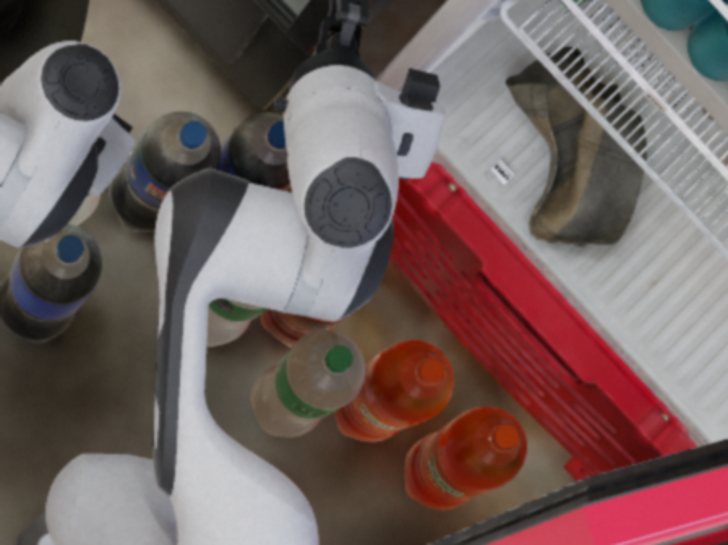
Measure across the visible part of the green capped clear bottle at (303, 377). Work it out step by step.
Actual size ≈ 8.6 cm
Edges: (286, 353), (329, 414)
Size in the image = √((329 - 286)² + (414 - 353)²) = 75 px
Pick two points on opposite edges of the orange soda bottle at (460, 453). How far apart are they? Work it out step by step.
Actual size ≈ 9.2 cm
Edges: (446, 425), (481, 494)
Size in the image = √((481 - 446)² + (494 - 425)²) = 77 px
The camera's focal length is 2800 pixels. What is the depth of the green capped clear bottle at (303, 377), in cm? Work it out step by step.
Depth = focal length · actual size / size in the image = 2800 · 8.6 / 75 = 321.1 cm
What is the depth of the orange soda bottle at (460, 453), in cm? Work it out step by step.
Depth = focal length · actual size / size in the image = 2800 · 9.2 / 77 = 334.5 cm
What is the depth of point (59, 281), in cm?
314.1
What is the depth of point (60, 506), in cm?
256.0
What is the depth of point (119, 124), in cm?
254.6
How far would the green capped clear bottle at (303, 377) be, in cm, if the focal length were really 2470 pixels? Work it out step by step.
Depth = focal length · actual size / size in the image = 2470 · 8.6 / 75 = 283.2 cm
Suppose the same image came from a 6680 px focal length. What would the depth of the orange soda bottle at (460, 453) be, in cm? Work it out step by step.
Depth = focal length · actual size / size in the image = 6680 · 9.2 / 77 = 798.1 cm
